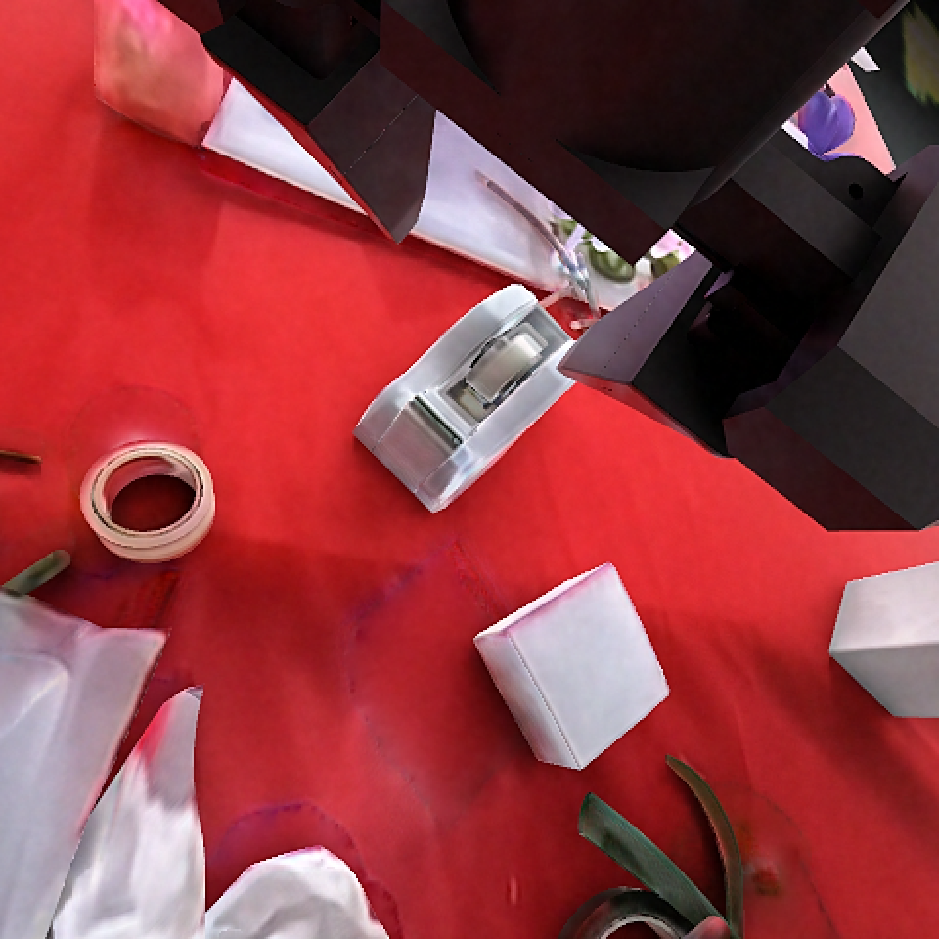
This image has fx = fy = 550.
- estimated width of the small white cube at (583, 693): 6 centimetres
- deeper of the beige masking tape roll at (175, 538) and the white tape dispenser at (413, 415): the white tape dispenser
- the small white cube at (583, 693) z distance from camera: 18 centimetres
